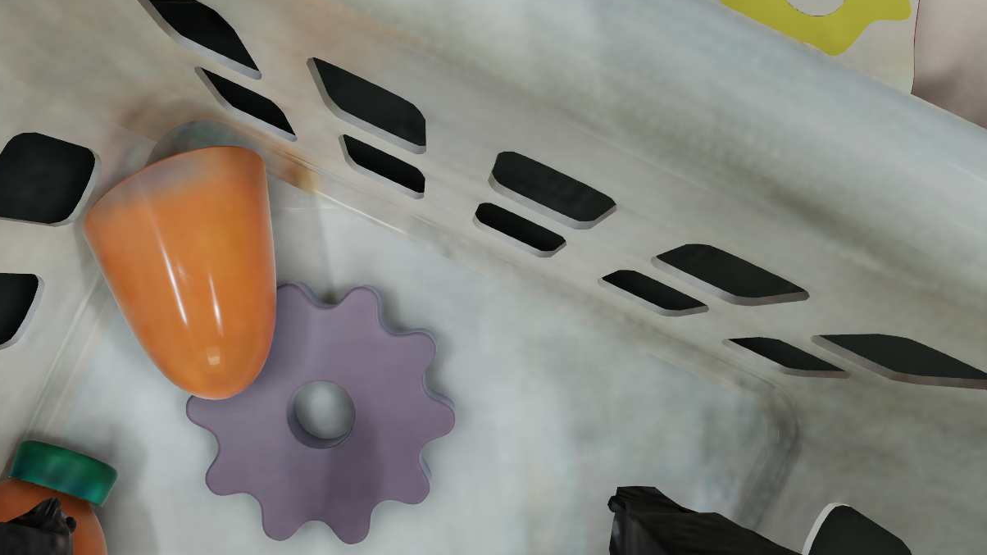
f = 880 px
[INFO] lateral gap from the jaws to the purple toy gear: Left 2.3 cm
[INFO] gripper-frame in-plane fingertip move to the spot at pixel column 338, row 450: Left 1.1 cm; down 2.9 cm
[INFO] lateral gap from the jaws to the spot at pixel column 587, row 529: Right 3.9 cm
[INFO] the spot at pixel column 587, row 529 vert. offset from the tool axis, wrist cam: Down 5.0 cm
